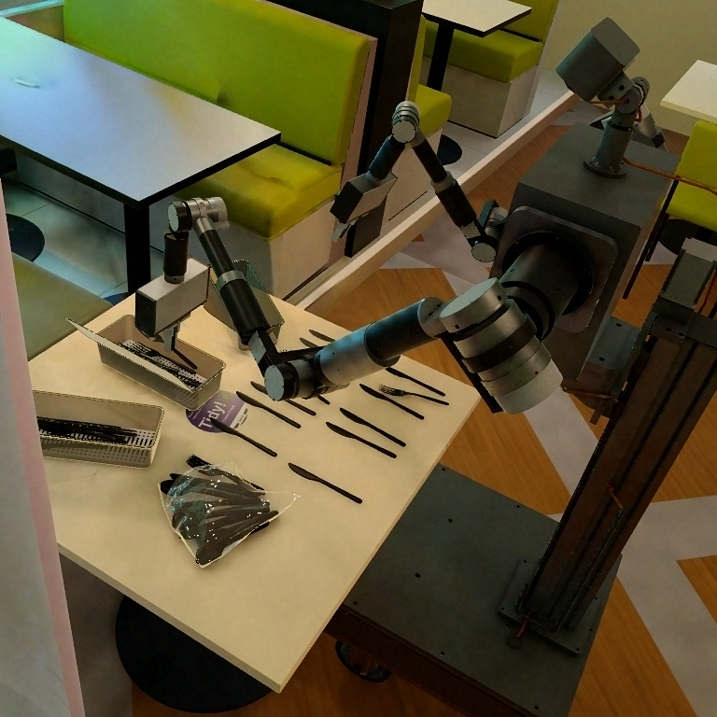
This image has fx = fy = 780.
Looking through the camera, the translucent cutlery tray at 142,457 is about 1.38 m away.
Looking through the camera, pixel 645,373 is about 1.24 m away.
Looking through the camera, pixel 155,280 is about 1.40 m away.
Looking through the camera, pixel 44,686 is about 0.87 m away.
